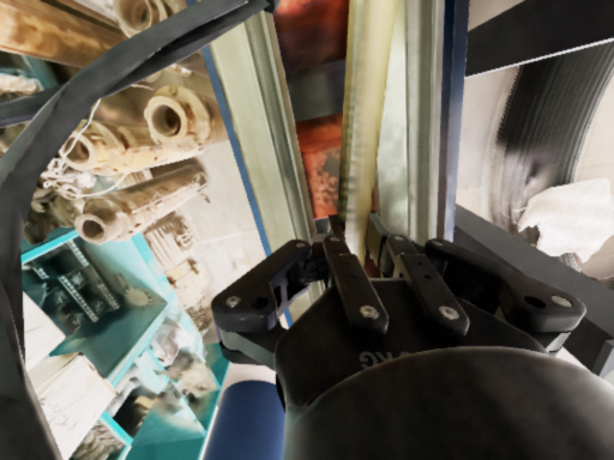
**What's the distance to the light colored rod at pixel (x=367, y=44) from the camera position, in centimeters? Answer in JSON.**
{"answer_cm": 11.4}

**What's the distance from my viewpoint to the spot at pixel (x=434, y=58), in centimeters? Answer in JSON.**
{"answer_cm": 26.4}

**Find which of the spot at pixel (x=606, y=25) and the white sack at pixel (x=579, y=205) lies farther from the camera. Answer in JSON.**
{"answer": "white sack at pixel (x=579, y=205)"}

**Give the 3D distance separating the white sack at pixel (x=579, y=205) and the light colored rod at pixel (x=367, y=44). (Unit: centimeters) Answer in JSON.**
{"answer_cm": 130.9}

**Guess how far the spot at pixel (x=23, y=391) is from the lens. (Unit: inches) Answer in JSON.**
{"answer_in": 1.1}

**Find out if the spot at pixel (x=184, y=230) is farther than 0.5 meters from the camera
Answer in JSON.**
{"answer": true}

